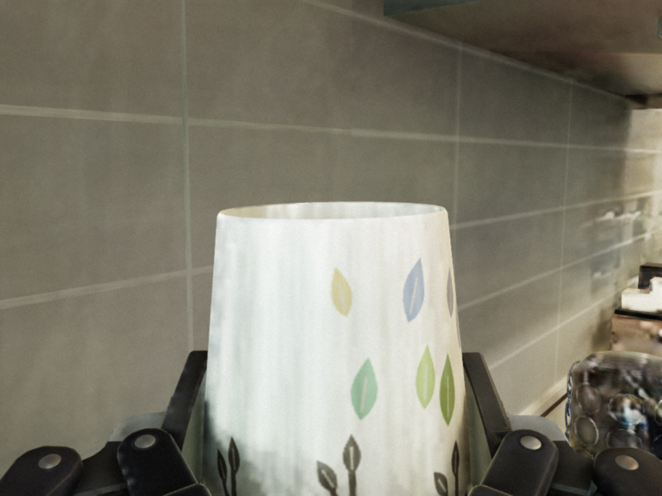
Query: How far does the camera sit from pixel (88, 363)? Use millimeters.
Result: 382
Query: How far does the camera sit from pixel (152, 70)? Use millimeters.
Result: 399
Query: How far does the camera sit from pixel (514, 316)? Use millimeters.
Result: 923
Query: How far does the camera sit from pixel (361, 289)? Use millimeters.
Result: 134
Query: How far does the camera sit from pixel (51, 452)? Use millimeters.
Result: 131
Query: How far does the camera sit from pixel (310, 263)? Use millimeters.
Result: 134
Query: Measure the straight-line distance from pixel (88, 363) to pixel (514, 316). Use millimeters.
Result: 686
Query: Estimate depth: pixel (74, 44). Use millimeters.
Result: 357
